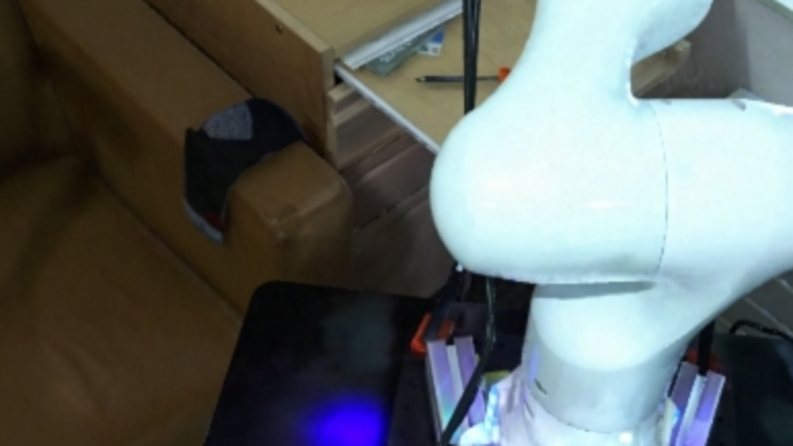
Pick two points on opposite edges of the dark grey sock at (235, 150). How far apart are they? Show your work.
Real size: about 15.6 cm
Endpoints: (185, 206), (278, 104)
Apparent size = sqrt((278 - 185)^2 + (206 - 104)^2) = 138 px
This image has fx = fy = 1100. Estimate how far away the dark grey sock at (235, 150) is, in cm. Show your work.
Depth = focal length * real size / apparent size = 1100 * 15.6 / 138 = 124.3 cm
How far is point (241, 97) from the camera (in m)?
1.30
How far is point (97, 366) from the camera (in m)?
1.28
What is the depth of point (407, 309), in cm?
105.9
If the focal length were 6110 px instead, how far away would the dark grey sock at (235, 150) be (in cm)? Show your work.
Depth = focal length * real size / apparent size = 6110 * 15.6 / 138 = 690.7 cm
